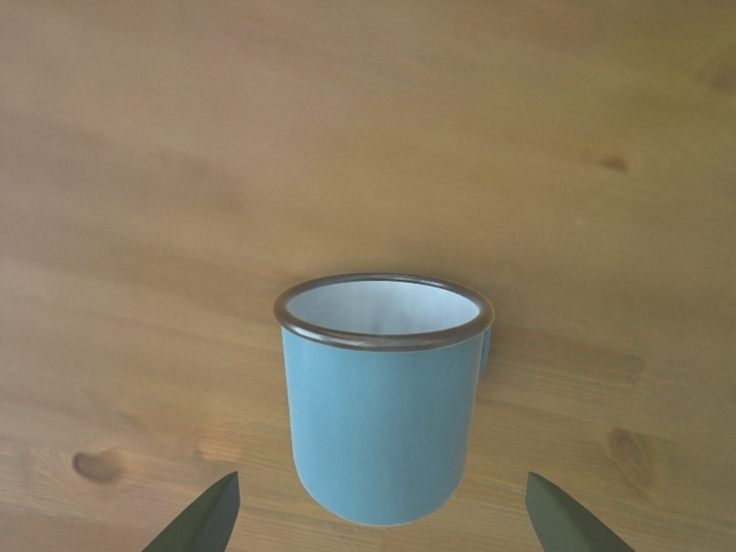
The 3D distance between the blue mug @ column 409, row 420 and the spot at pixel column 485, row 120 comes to 0.15m.
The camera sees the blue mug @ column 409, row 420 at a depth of 0.10m.
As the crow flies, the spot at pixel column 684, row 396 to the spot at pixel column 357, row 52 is 0.27m.
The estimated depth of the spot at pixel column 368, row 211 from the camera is 0.18m.
